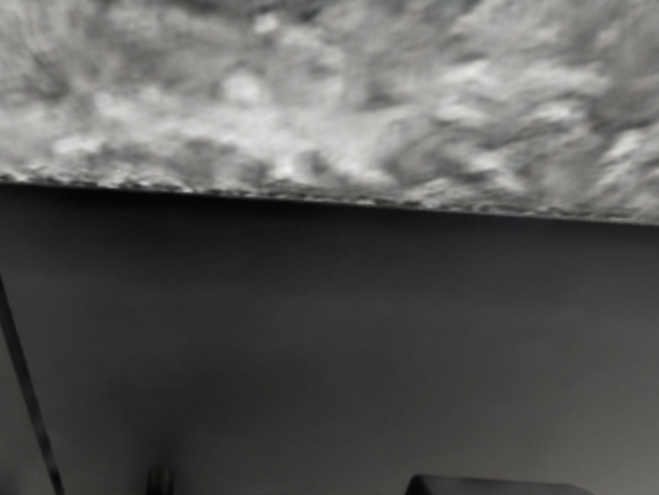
The surface at column 47, row 240 is at a depth of 8.2 centimetres.
In camera coordinates, the surface at column 31, row 60 has a depth of 4.9 centimetres.
The estimated depth of the surface at column 11, row 451 from the camera is 13.7 centimetres.
Between the surface at column 457, row 225 and the surface at column 257, row 381, the object deeper in the scene is the surface at column 257, row 381.
In camera coordinates, the surface at column 203, row 203 has a depth of 8.5 centimetres.
The z-distance from the camera to the surface at column 44, row 416 is 12.5 centimetres.
